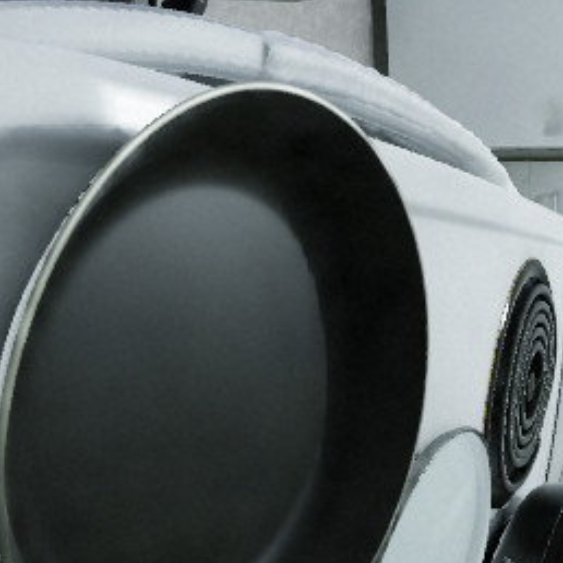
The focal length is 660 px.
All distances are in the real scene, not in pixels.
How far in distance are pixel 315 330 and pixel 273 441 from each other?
4.8cm

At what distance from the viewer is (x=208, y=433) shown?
22.2 cm

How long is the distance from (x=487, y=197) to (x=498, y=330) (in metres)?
0.12

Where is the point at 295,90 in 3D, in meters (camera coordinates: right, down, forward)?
(0.006, -0.057, 0.194)

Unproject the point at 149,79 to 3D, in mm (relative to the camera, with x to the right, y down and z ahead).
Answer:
(-41, -66, 205)

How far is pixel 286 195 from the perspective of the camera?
0.803 feet

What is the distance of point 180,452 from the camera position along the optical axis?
0.692 feet

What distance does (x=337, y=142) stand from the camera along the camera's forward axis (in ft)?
0.75

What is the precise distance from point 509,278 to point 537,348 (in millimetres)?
104

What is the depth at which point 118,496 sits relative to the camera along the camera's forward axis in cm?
19.1

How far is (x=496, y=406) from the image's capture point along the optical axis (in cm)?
67.5

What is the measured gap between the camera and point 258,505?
248 mm

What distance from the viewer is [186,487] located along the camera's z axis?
0.21 m
